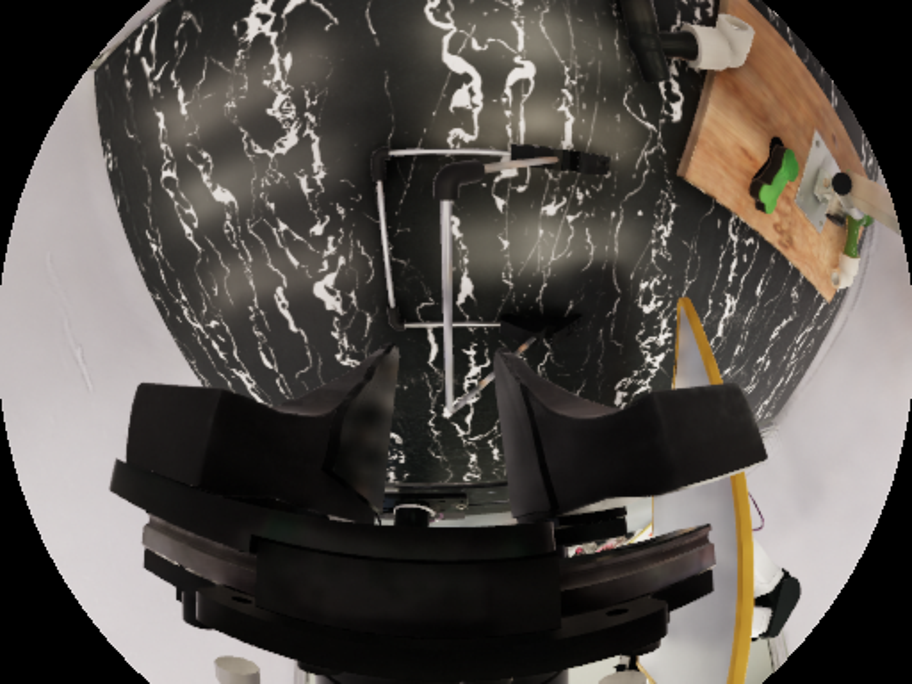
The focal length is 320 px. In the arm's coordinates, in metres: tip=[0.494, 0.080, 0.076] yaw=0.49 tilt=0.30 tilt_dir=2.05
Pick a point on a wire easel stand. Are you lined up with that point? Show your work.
Wire easel stand: pixel (471, 173)
Going straight down, the gripper lands at: (445, 322)
Offset right in the picture ≈ 0.012 m
Offset up in the picture ≈ 0.069 m
Picture right, in the arm's axes = (cos(yaw), sin(yaw)) = (cos(0.49), sin(0.49)) = (0.882, 0.471)
Picture up, in the arm's axes = (-sin(yaw), cos(yaw)) = (-0.471, 0.882)
Move = offset right * picture right + offset up * picture up = 0.012 * (0.882, 0.471) + 0.069 * (-0.471, 0.882) = (-0.022, 0.067) m
Goal = tip + move = (0.494, 0.080) + (-0.022, 0.067) = (0.472, 0.147) m
Distance to move = sqrt((-0.022)^2 + 0.067^2) = 0.071 m
Lined up (within 0.02 m)? 0.071 >= 0.02, so no
